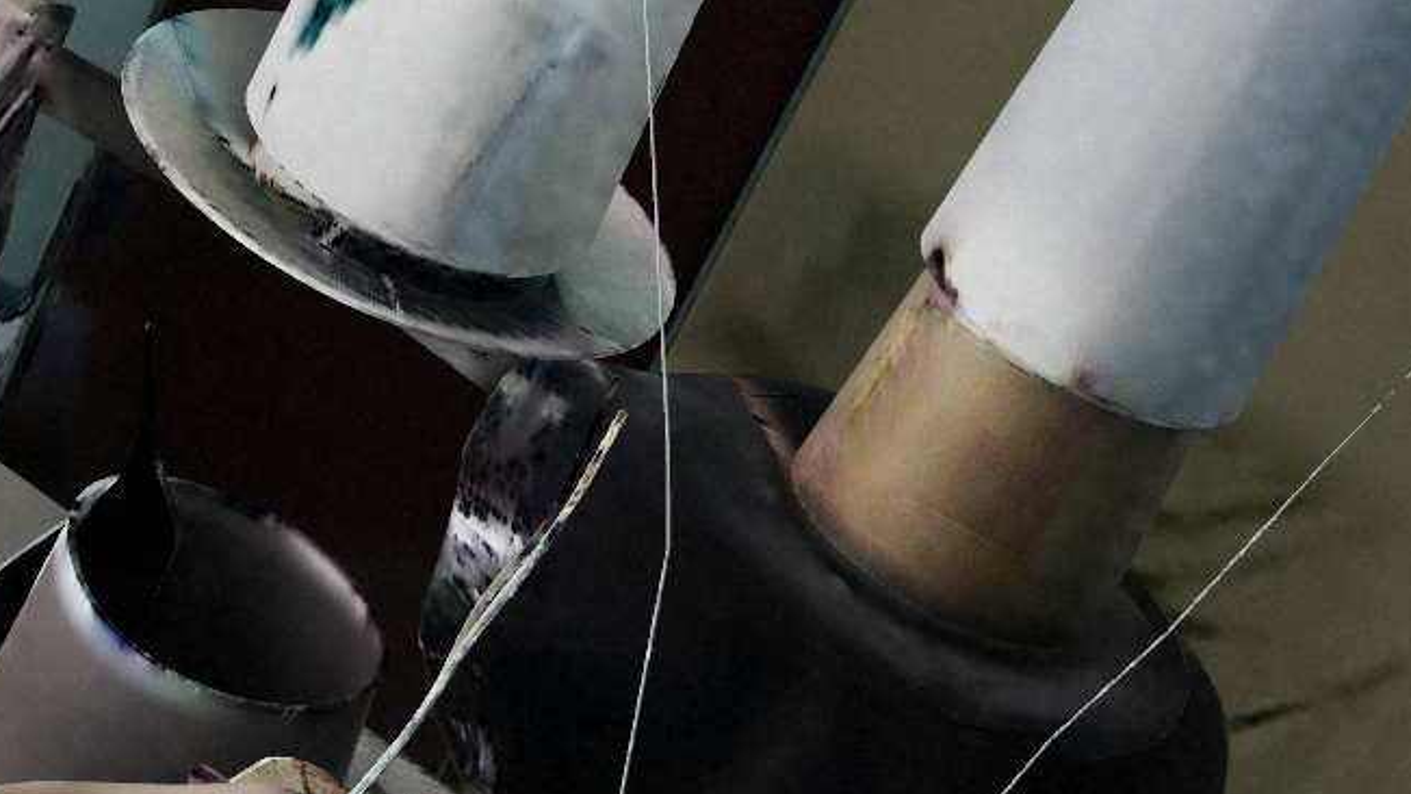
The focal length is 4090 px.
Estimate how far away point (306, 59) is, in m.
0.808
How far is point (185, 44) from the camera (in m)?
0.860
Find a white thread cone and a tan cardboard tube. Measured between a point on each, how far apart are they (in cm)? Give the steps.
White thread cone: at (1243, 152), depth ≈ 74.6 cm
Tan cardboard tube: at (987, 510), depth ≈ 78.7 cm
Difference across the image ≈ 7.4 cm
Depth difference = 78.7 - 74.6 = 4.1 cm
Distance = √(difference across the image² + depth difference²) = √(7.4² + 4.1²) = 8.5 cm
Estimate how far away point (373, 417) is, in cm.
121.6
